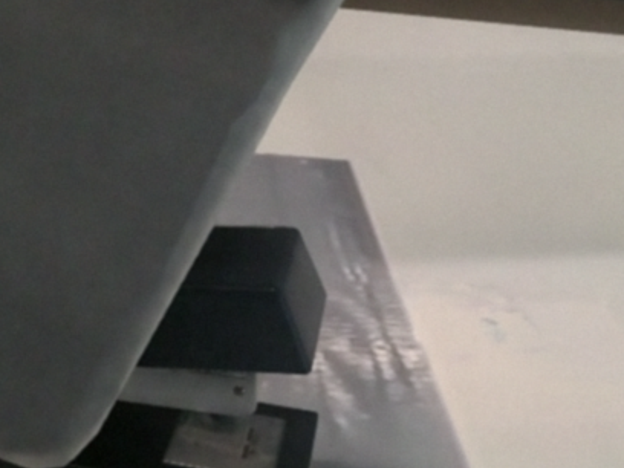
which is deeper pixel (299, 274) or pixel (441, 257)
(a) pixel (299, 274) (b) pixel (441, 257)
b
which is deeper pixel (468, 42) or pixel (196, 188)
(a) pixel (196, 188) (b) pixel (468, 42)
b
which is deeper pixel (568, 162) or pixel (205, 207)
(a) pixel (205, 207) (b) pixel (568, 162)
b
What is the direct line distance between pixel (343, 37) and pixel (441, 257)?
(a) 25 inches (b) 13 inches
b
